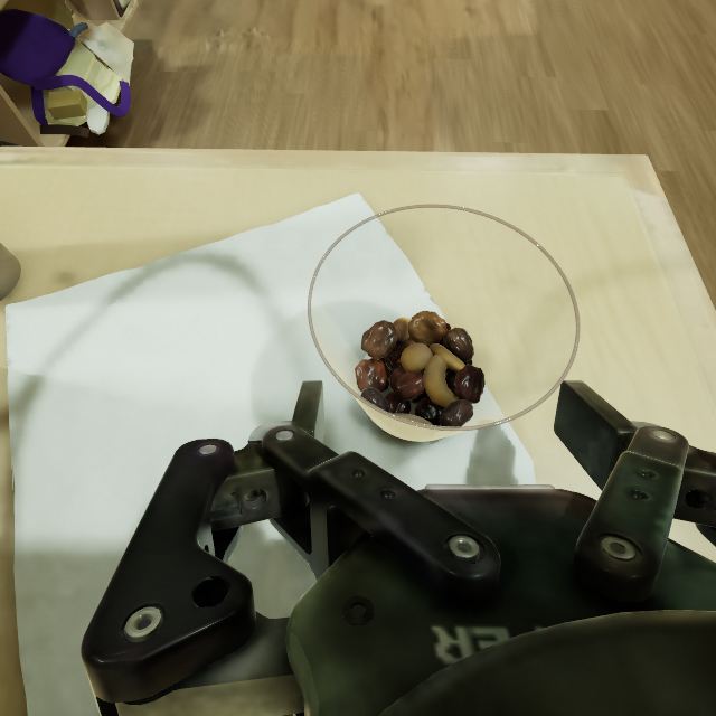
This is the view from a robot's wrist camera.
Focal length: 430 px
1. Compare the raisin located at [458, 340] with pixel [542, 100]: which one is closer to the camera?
The raisin located at [458, 340], I think.
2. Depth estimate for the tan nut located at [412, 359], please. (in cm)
It's roughly 18.5 cm from the lens.
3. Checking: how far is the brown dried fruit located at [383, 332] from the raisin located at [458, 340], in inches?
Just about 1.3 in.
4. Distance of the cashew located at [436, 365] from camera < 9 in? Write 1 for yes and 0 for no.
1
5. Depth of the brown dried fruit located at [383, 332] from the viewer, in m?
The brown dried fruit located at [383, 332] sits about 0.191 m away.
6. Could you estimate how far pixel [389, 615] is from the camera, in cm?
The camera is 6.8 cm from pixel [389, 615].
